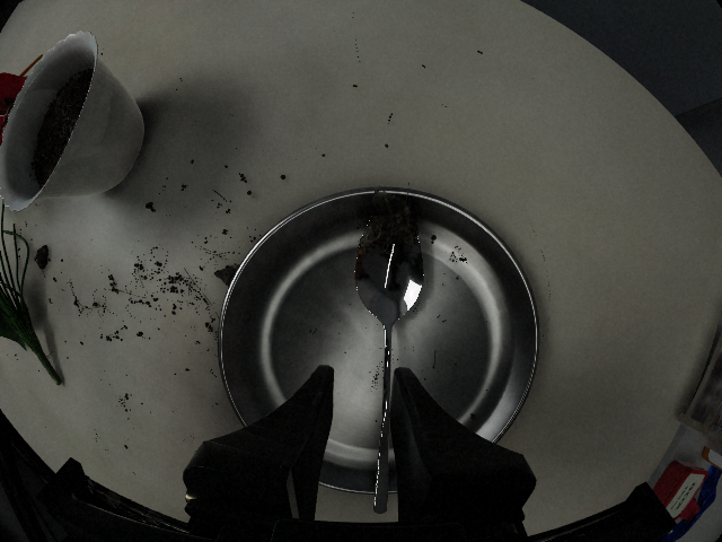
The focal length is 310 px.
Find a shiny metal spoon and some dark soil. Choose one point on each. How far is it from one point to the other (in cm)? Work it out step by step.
Shiny metal spoon: at (396, 286), depth ≈ 18.1 cm
Dark soil: at (390, 212), depth ≈ 16.4 cm
Gap across the image ≈ 4.1 cm
Depth gap = 18.1 - 16.4 = 1.7 cm
Straight-line distance = sqrt(gap across the image^2 + depth gap^2) = sqrt(4.1^2 + 1.7^2) = 4.4 cm
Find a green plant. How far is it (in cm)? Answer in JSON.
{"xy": [16, 322], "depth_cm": 15.5}
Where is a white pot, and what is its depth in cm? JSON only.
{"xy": [114, 151], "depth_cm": 14.6}
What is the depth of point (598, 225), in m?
0.183
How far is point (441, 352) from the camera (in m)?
0.185
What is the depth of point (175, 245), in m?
0.186
